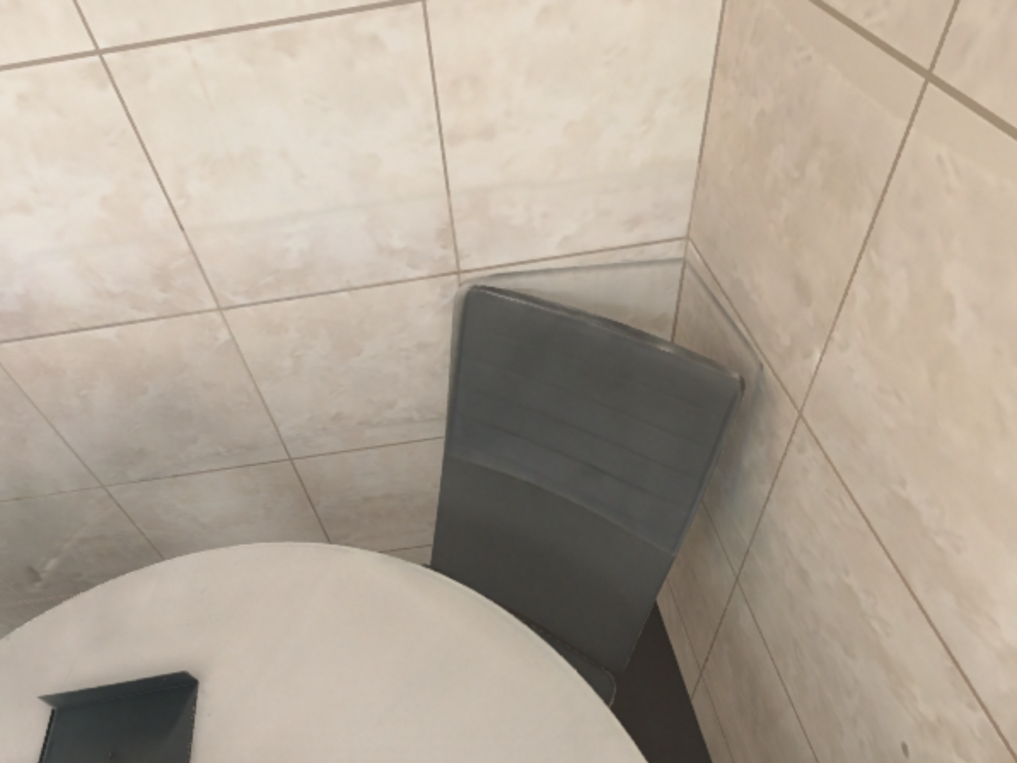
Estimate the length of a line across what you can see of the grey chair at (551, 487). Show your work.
Physical span ~ 40.2 cm
Opposite edges: (443, 443), (682, 542)
Span in the image = sqrt((682 - 443)**2 + (542 - 443)**2) = 259 px
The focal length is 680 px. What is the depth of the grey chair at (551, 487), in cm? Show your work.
Depth = focal length * physical span / span in the image = 680 * 40.2 / 259 = 105.5 cm
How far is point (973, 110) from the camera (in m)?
0.469
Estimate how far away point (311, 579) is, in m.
0.897
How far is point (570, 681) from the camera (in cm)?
76.6
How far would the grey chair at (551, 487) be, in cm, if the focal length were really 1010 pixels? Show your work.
Depth = focal length * physical span / span in the image = 1010 * 40.2 / 259 = 156.8 cm
